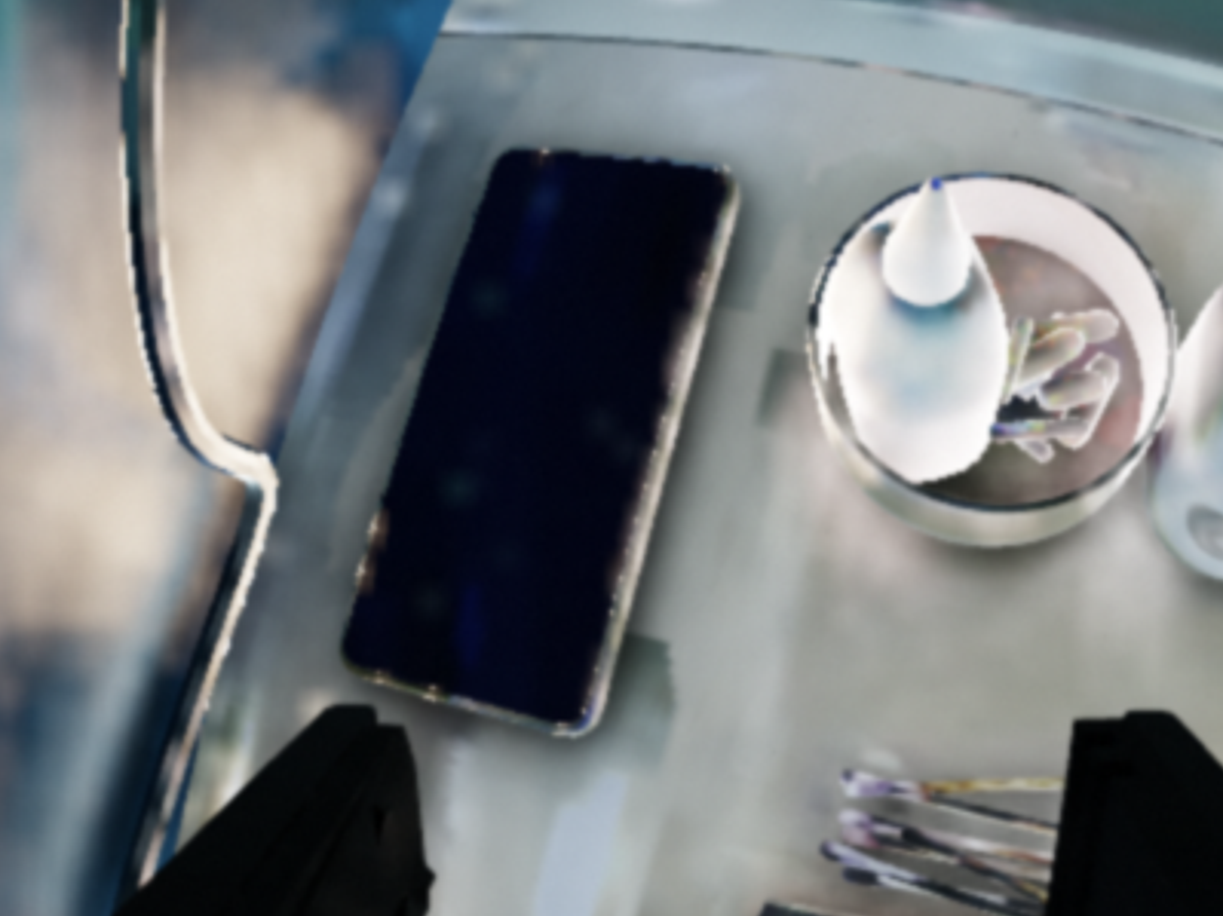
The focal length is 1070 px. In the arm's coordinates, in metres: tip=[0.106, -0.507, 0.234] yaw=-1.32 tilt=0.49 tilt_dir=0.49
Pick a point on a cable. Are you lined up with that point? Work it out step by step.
Cable: pixel (133, 142)
Going straight down, the gripper lands at: (857, 782)
Offset right in the picture ≈ -0.123 m
Offset up in the picture ≈ 0.113 m
Picture right, in the arm's axes = (cos(yaw), sin(yaw)) = (cos(-1.32), sin(-1.32)) = (0.248, -0.969)
Picture up, in the arm's axes = (-sin(yaw), cos(yaw)) = (0.969, 0.248)
Move = offset right · picture right + offset up · picture up = -0.123 · (0.248, -0.969) + 0.113 · (0.969, 0.248) = (0.079, 0.147) m
Target = tip + move = (0.106, -0.507) + (0.079, 0.147) = (0.185, -0.360) m
Length of the move = √(0.079² + 0.147²) = 0.167 m
Lined up (within 0.02 m)? 0.167 ≥ 0.02, so no
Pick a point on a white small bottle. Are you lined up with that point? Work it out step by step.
White small bottle: pixel (939, 366)
Going straight down, the gripper lands at: (857, 782)
Offset right in the picture ≈ 0.020 m
Offset up in the picture ≈ 0.077 m
Picture right, in the arm's axes = (cos(yaw), sin(yaw)) = (cos(-1.32), sin(-1.32)) = (0.248, -0.969)
Picture up, in the arm's axes = (-sin(yaw), cos(yaw)) = (0.969, 0.248)
Move = offset right · picture right + offset up · picture up = 0.020 · (0.248, -0.969) + 0.077 · (0.969, 0.248) = (0.080, 0.000) m
Target = tip + move = (0.106, -0.507) + (0.080, 0.000) = (0.186, -0.507) m
Length of the move = √(0.080² + 0.000²) = 0.080 m
Lined up (within 0.02 m)? 0.080 ≥ 0.02, so no
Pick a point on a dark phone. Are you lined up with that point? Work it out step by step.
Dark phone: pixel (510, 369)
Going straight down, the gripper lands at: (857, 782)
Offset right in the picture ≈ -0.088 m
Offset up in the picture ≈ 0.106 m
Picture right, in the arm's axes = (cos(yaw), sin(yaw)) = (cos(-1.32), sin(-1.32)) = (0.248, -0.969)
Picture up, in the arm's axes = (-sin(yaw), cos(yaw)) = (0.969, 0.248)
Move = offset right · picture right + offset up · picture up = -0.088 · (0.248, -0.969) + 0.106 · (0.969, 0.248) = (0.081, 0.112) m
Target = tip + move = (0.106, -0.507) + (0.081, 0.112) = (0.187, -0.395) m
Length of the move = √(0.081² + 0.112²) = 0.138 m
Lined up (within 0.02 m)? 0.138 ≥ 0.02, so no
